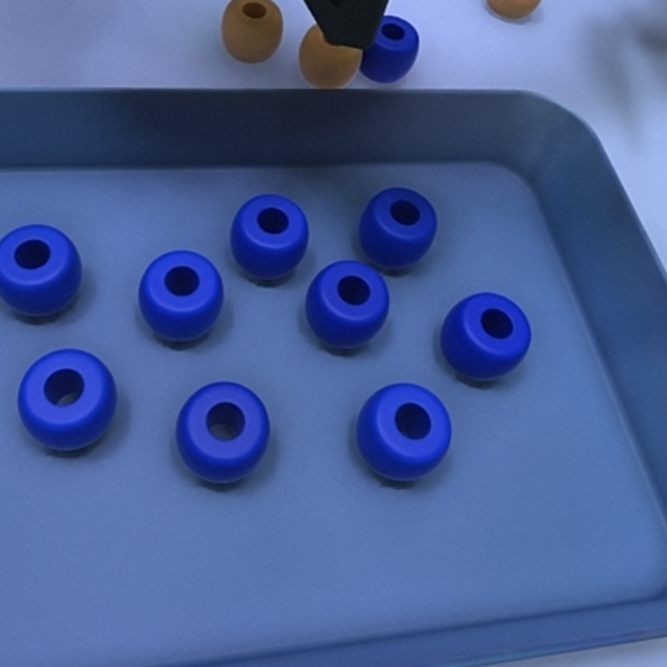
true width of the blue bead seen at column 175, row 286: 2.7 cm
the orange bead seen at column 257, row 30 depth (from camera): 28.5 cm
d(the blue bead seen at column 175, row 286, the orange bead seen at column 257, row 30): 12.6 cm
